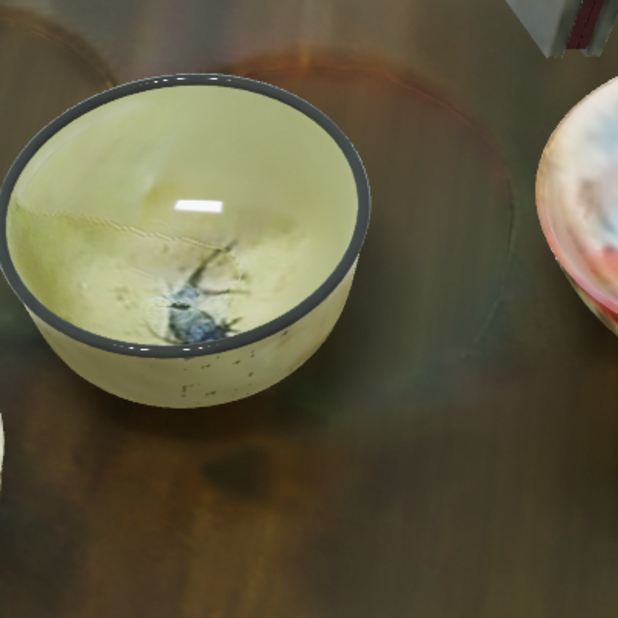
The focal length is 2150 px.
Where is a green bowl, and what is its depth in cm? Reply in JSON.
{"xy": [161, 202], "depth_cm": 70.3}
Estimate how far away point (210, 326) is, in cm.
68.2
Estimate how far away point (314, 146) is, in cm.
67.6
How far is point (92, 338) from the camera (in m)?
0.620
